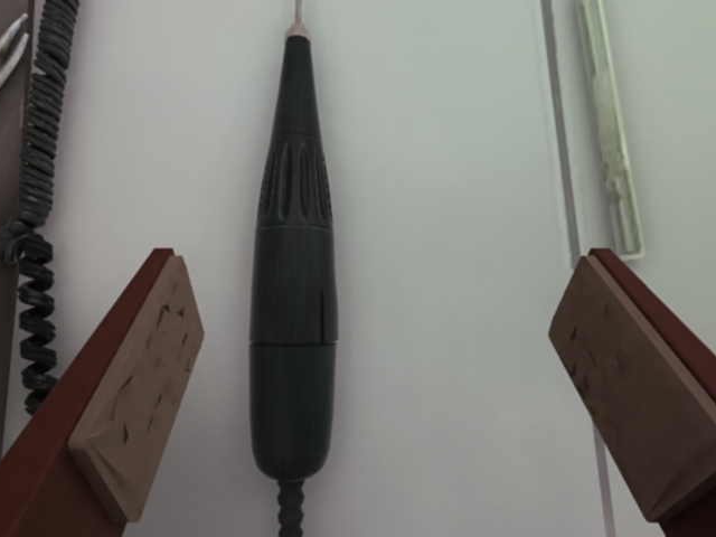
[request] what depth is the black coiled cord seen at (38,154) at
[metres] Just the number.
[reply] 0.145
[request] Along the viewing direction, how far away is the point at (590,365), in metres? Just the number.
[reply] 0.078
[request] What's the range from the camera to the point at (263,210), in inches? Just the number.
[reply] 5.3
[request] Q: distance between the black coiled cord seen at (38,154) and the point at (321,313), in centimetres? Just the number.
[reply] 11.7
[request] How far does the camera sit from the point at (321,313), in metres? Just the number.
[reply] 0.129
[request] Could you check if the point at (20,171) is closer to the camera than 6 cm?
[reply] no
